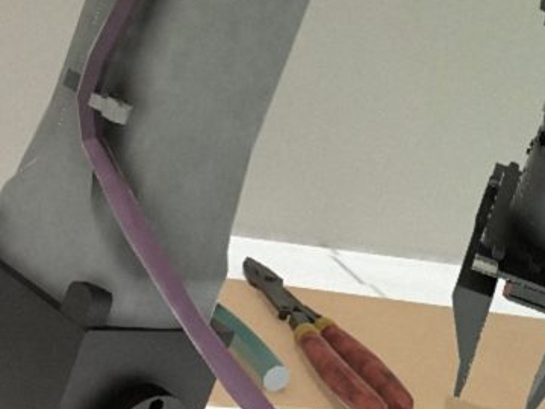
farther item, the point at (520, 253) vs the point at (133, 124):
point at (520, 253)
camera depth of the point at (61, 196) (centimetres):
36.7
the point at (417, 384) or the point at (220, 199) in front:
point at (220, 199)
distance from camera to the point at (40, 132) (centimetres):
37.8
lens-to-point at (274, 6) distance (centimetres):
36.4
